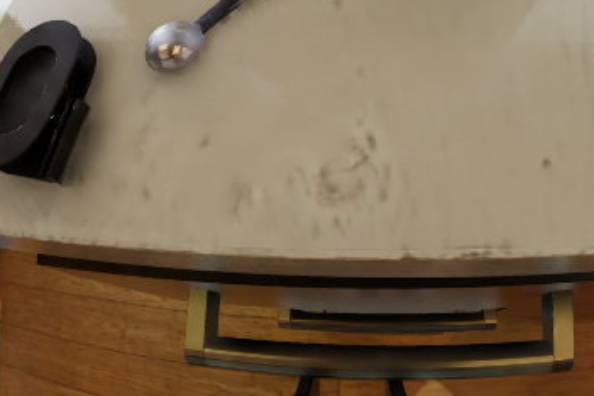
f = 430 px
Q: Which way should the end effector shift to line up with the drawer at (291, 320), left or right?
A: Left
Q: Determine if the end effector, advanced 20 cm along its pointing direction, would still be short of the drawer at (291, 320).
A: No
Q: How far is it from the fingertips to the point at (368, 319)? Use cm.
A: About 13 cm
